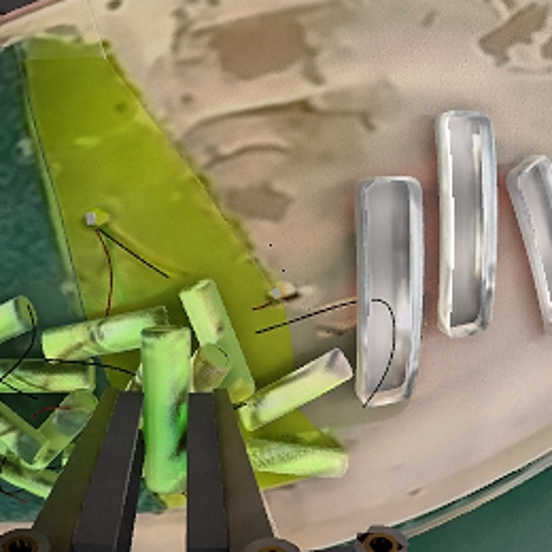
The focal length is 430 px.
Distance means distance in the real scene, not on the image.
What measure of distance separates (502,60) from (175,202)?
0.178 meters

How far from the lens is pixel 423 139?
181 mm

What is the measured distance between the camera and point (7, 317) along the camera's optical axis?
145 millimetres

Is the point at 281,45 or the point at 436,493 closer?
the point at 281,45

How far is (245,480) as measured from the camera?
0.084 metres

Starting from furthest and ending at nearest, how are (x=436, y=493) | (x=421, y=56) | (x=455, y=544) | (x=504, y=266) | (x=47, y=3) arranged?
(x=455, y=544) > (x=436, y=493) > (x=504, y=266) > (x=421, y=56) > (x=47, y=3)

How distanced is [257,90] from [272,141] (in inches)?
0.85

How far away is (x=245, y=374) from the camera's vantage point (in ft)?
0.570

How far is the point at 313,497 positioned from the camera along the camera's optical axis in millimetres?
217

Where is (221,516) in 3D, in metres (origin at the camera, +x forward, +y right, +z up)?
(0.074, -0.009, -0.046)

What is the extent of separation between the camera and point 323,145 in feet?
0.566

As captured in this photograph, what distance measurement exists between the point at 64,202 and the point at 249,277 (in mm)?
82

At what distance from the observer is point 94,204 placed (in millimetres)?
158

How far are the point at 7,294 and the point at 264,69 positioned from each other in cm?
14.4

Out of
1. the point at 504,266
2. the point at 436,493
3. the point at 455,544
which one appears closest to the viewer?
the point at 504,266

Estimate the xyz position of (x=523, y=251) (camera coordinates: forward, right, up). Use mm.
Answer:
(207, 134, 12)

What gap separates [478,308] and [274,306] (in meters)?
0.106

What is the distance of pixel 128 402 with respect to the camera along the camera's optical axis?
11.3 cm

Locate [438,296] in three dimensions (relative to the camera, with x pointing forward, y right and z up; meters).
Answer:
(0.201, 0.080, -0.010)

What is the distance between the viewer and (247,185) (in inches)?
6.69

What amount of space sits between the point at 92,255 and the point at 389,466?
19.0cm

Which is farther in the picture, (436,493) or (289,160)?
(436,493)

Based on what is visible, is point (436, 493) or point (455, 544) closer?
point (436, 493)
